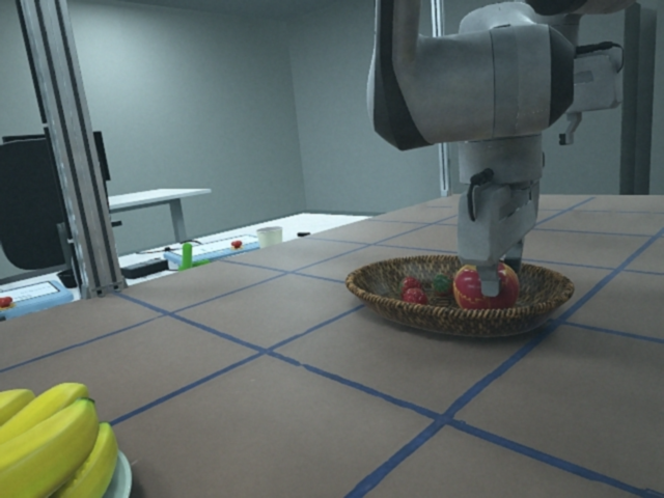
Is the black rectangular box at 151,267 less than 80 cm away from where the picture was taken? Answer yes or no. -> no
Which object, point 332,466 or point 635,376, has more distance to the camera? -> point 635,376
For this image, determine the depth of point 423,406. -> 42.3 cm
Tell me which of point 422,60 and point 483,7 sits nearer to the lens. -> point 422,60
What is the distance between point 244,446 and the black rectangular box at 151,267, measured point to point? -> 105.0 cm
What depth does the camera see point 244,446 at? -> 39.2 cm
